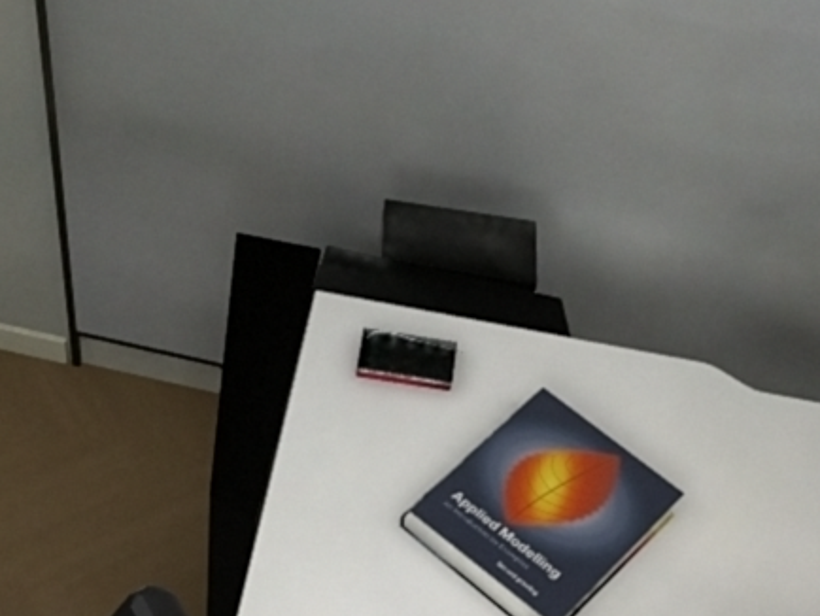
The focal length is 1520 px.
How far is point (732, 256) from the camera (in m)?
2.130
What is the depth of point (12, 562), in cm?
247.2
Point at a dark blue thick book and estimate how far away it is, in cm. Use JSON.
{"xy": [573, 492], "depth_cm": 167.7}
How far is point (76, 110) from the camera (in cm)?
220.5
